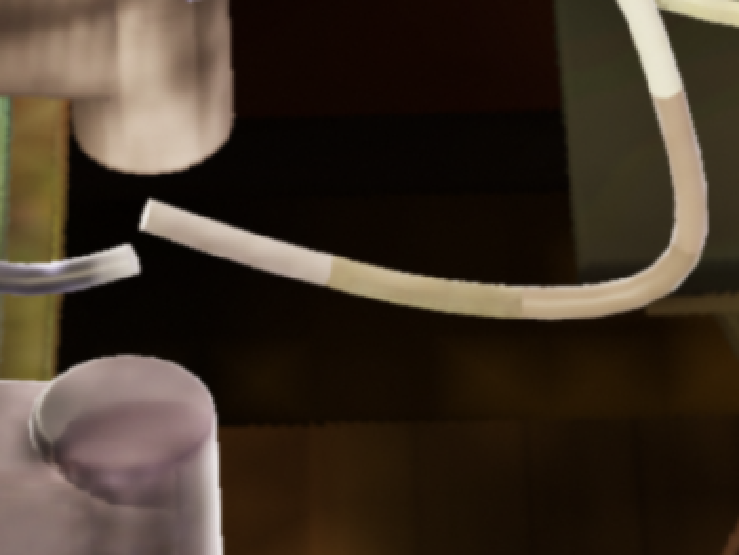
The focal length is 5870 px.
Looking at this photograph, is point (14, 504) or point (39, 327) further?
point (39, 327)

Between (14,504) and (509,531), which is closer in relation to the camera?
(14,504)

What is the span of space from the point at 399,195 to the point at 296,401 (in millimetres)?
55

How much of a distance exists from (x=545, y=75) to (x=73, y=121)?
0.298 ft

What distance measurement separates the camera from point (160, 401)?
41.60 inches

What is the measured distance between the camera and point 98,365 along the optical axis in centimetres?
106.5

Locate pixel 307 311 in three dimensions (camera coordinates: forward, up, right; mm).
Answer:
(1156, -7, -12)

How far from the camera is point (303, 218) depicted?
1.142 metres

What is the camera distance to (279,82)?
1121 mm

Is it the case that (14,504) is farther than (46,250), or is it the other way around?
(46,250)

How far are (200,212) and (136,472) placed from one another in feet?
0.357

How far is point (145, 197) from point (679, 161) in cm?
12.8

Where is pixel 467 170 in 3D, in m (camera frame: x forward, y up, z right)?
(1.135, 0.021, 0.019)

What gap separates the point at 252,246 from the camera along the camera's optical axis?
107.4cm

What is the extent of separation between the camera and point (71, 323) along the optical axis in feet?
3.795

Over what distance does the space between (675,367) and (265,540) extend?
9.3cm

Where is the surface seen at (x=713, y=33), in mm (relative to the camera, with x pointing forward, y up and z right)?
(1116, 46, 65)

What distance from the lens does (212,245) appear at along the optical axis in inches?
42.25

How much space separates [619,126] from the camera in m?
1.129

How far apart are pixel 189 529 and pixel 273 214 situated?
10.3cm

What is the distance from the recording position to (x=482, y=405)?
3.842 feet
